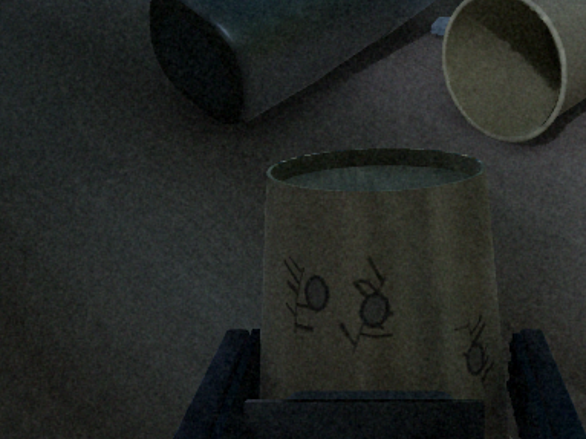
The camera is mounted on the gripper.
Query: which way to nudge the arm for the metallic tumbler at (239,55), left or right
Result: left
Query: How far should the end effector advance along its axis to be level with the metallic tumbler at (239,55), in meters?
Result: approximately 0.162 m
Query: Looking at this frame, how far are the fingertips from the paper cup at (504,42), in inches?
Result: approximately 9.4 in
